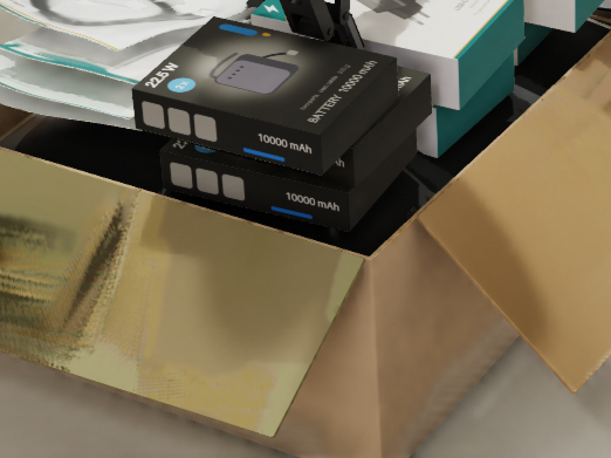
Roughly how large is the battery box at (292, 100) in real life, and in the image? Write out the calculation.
True span ~ 14.0 cm
Opposite edges: (153, 69), (376, 120)
Span in pixels = sqrt((376 - 153)**2 + (120 - 69)**2) = 229 px
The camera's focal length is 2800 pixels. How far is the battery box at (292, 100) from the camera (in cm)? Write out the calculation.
Distance from the camera = focal length * true span / span in pixels = 2800 * 14.0 / 229 = 171.2 cm
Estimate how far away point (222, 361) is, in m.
1.685
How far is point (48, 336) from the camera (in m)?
1.740
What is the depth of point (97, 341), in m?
1.725
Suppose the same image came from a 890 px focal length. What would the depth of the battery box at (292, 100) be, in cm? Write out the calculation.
Distance from the camera = focal length * true span / span in pixels = 890 * 14.0 / 229 = 54.4 cm
